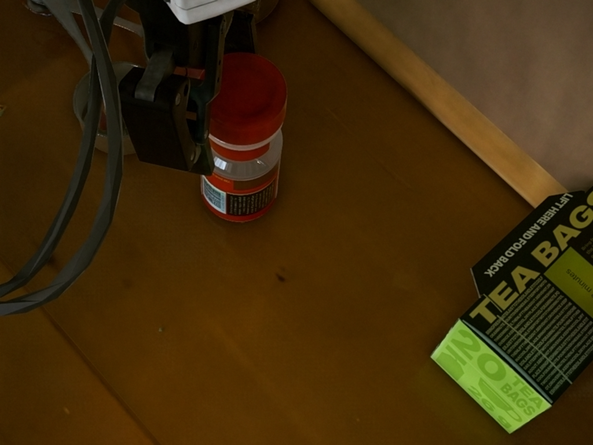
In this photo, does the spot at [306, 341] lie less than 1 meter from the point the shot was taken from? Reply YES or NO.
YES
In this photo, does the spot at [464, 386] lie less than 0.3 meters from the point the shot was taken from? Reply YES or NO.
NO
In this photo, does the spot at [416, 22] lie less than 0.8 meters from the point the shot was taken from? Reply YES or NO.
YES
